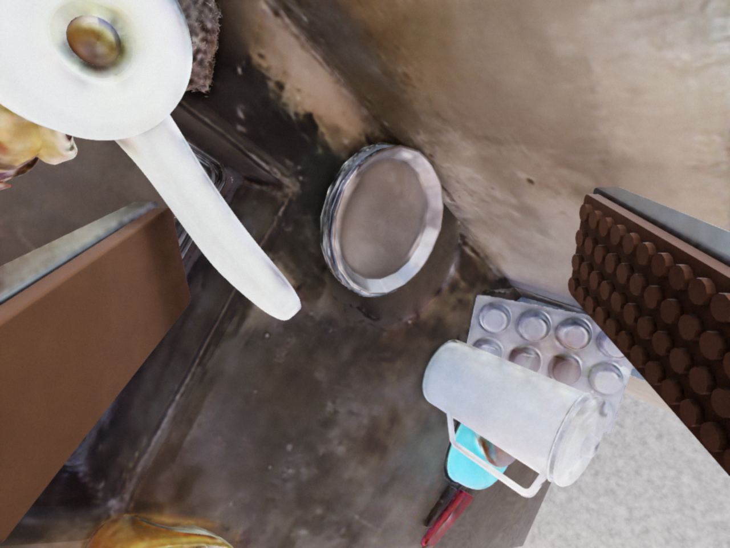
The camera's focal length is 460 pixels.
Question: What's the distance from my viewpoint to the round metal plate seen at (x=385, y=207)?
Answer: 0.639 metres

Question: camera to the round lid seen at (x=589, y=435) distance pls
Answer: 0.735 metres

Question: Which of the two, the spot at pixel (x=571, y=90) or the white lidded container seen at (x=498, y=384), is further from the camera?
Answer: the white lidded container seen at (x=498, y=384)

